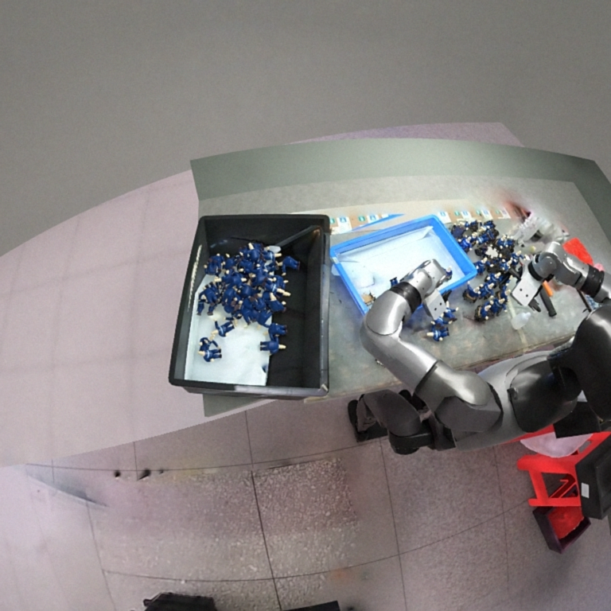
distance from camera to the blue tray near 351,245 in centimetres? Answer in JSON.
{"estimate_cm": 83.4}
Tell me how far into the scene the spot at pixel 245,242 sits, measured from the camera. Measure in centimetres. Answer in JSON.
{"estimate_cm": 83.8}
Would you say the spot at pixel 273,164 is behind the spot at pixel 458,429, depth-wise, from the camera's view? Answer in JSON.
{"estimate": true}
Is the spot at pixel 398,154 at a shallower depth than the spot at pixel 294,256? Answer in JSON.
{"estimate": false}
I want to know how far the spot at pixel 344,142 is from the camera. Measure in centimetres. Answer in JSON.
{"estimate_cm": 108.1}
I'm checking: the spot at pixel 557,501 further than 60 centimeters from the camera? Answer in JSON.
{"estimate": true}
